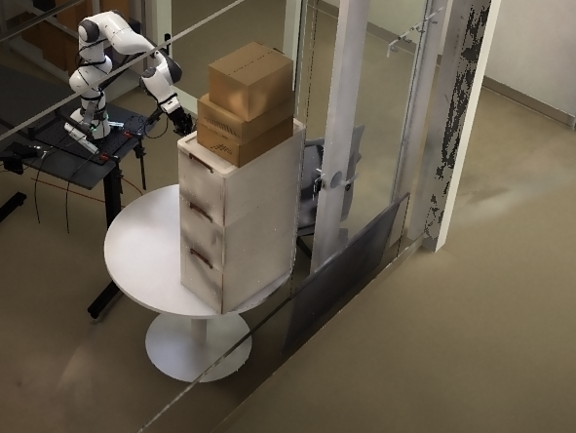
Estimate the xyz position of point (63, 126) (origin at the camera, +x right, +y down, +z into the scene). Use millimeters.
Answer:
(-1112, -447, 5014)

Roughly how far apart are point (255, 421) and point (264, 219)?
1182mm

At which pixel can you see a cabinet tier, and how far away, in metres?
[223, 202], 4.076 metres

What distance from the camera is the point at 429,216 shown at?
19.156ft

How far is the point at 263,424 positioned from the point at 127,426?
666 millimetres

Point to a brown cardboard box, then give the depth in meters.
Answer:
(221,116), 3.932 meters

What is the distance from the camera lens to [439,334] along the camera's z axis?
18.017ft

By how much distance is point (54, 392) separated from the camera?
5.051m

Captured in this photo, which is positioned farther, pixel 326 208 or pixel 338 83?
pixel 326 208

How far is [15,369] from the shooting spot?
5.142m

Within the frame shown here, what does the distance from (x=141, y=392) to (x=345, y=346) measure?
3.615 feet

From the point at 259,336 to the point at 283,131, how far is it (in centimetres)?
163.0

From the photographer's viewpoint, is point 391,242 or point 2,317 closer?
point 2,317

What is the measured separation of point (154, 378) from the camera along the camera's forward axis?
202.85 inches

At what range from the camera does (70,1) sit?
273.0cm

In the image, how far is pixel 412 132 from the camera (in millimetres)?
5398

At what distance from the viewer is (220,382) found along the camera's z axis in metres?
5.161

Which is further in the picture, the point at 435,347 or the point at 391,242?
the point at 391,242

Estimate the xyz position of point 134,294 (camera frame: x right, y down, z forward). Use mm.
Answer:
(-695, 352, 4594)
